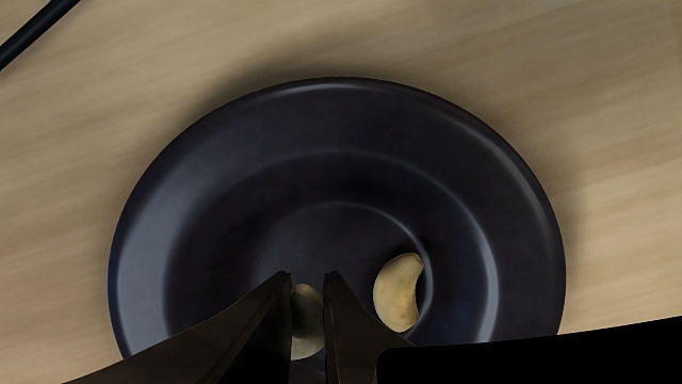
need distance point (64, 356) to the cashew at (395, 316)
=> 3.8 inches.
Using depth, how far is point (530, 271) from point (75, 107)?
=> 4.6 inches.
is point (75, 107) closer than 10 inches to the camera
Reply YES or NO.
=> YES.
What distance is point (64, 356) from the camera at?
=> 6.7 inches.
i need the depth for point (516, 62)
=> 5.7 inches.
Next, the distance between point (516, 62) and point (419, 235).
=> 1.9 inches.
